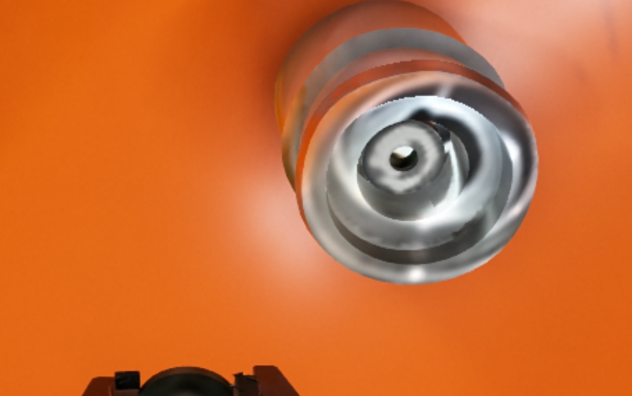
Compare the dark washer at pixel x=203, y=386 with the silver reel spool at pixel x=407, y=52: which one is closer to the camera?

The dark washer

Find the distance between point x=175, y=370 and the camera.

93 millimetres

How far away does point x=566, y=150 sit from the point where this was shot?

153 millimetres

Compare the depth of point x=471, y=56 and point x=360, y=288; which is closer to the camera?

Point x=471, y=56

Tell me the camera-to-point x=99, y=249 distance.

151 millimetres

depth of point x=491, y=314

170 millimetres

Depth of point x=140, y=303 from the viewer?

159 millimetres

